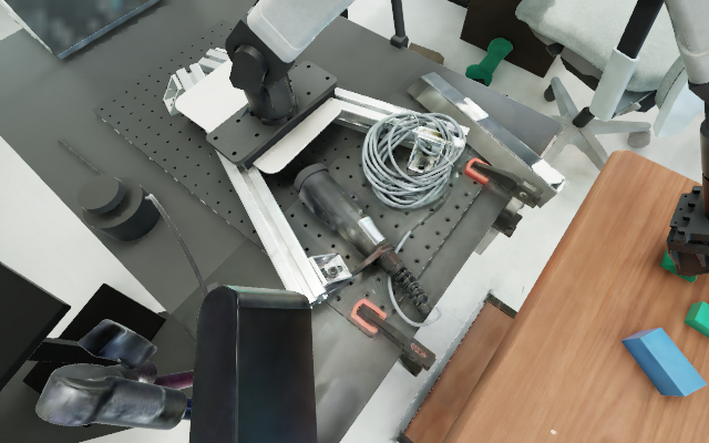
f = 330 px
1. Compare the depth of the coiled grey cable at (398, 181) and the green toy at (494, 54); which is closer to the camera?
the coiled grey cable
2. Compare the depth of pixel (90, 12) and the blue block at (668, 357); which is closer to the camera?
the blue block at (668, 357)
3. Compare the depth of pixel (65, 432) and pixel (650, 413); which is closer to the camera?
pixel (650, 413)
